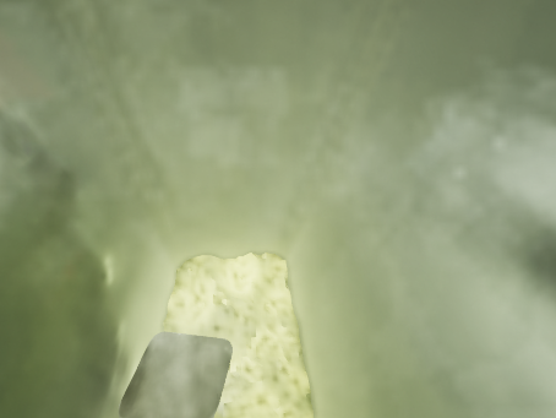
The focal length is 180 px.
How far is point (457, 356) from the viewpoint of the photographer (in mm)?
150

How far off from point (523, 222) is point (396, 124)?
0.430 ft

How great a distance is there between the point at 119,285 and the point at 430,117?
1.362 feet

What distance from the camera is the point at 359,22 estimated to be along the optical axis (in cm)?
21.4

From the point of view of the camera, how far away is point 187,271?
1.609 feet

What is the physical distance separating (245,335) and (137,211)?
354mm

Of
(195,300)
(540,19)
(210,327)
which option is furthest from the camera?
(195,300)

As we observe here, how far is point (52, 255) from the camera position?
0.158 metres

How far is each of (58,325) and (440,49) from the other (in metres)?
0.419

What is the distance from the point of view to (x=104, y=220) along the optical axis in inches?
8.79

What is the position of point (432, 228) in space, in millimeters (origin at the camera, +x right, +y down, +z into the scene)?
(132, 16, 166)

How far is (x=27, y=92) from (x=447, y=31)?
34.3cm

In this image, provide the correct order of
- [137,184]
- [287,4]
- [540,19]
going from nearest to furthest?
[540,19], [287,4], [137,184]

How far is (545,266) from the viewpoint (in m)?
0.110

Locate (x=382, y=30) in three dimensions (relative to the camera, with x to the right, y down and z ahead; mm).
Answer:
(118, -206, 210)

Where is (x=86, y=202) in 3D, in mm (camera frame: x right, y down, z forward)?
(-213, -8, 195)

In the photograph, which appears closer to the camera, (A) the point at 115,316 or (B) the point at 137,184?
(A) the point at 115,316

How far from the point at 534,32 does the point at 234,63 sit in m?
0.246

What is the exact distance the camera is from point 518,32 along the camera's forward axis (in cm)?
11.7

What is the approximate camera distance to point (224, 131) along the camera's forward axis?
0.924ft

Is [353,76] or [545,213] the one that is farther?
[353,76]

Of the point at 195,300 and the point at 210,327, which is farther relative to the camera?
the point at 195,300

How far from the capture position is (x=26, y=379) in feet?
0.462
